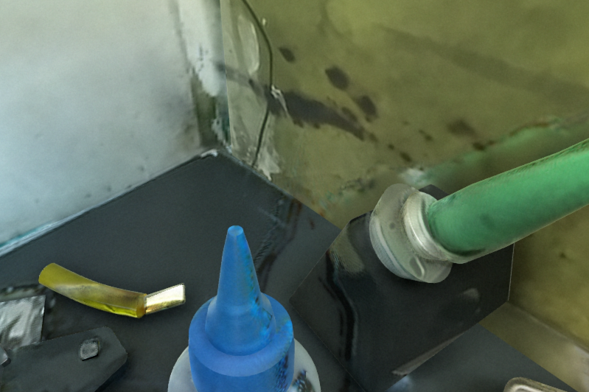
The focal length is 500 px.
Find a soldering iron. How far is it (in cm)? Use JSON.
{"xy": [587, 166], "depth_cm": 10.6}
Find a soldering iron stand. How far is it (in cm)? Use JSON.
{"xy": [357, 309], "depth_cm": 16.8}
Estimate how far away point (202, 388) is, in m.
0.106
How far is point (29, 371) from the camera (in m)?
0.184
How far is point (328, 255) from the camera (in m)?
0.173
